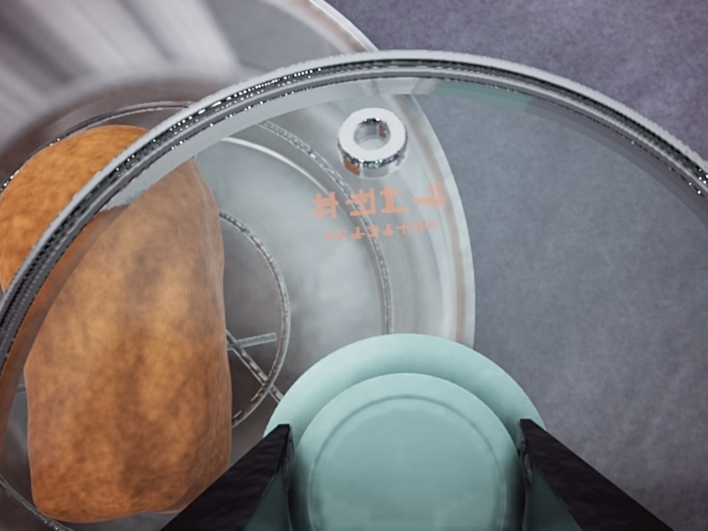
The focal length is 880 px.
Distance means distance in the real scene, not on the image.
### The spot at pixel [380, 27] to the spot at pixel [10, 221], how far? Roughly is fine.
13 centimetres.

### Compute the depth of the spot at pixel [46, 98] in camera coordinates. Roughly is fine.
26 centimetres.

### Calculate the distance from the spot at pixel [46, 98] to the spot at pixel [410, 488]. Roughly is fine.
19 centimetres.

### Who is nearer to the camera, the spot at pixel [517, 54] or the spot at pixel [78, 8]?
The spot at pixel [78, 8].

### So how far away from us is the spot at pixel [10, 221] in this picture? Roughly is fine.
20 centimetres.

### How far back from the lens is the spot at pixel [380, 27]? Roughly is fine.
28 centimetres.

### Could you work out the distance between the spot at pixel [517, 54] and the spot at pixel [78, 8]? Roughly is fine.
13 centimetres.

